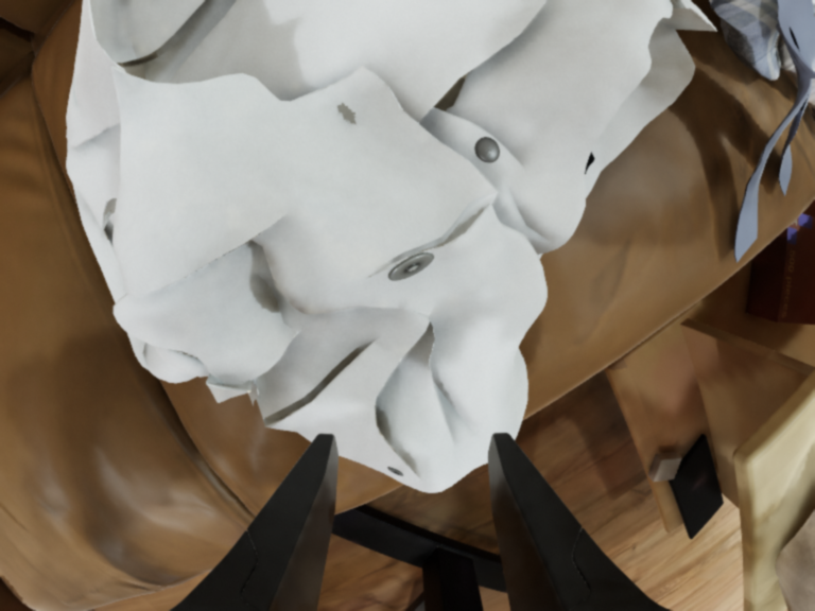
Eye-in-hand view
Q: Does the plaid garment located at x=759, y=23 appear on the left or right relative to the tool tip?
A: Right.
Q: pointing line of jaws within 0.036 m of the spot at x=291, y=215
A: No.
Q: what sideways move puts the gripper in line with the spot at x=84, y=221? Round it.
A: 0.19 m to the left.
Q: How far across, left or right, is the spot at x=57, y=370 from the jaws? Round it.
A: 0.27 m to the left.
Q: i need the depth for the plaid garment located at x=759, y=23
Round it.
A: 0.14 m.
Q: Give me the range from the camera to the spot at x=291, y=215. Round it.
A: 0.10 m.
